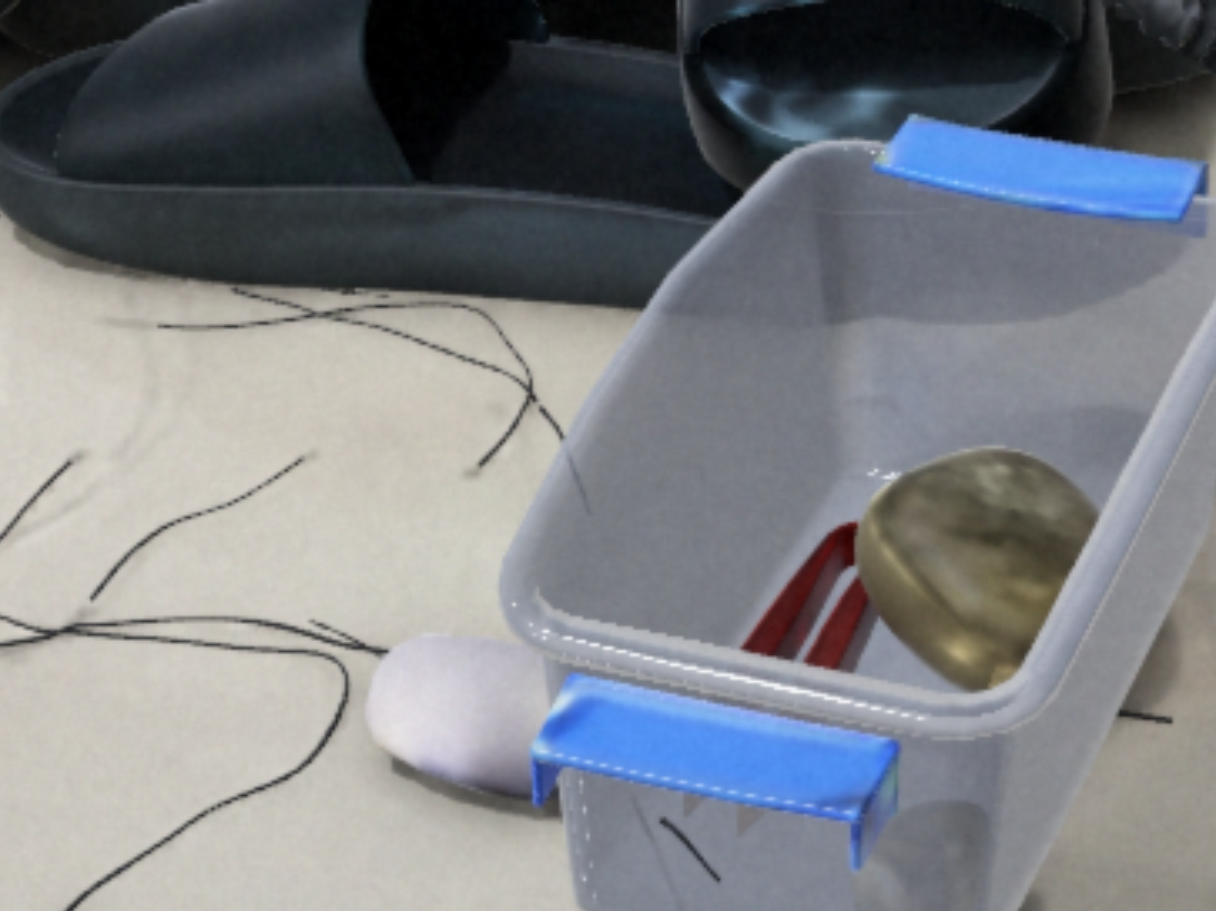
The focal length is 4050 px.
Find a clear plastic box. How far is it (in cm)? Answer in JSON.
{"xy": [775, 845], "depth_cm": 78.5}
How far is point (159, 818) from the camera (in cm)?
86.2
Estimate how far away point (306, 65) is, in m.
1.013
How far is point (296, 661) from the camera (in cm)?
90.4
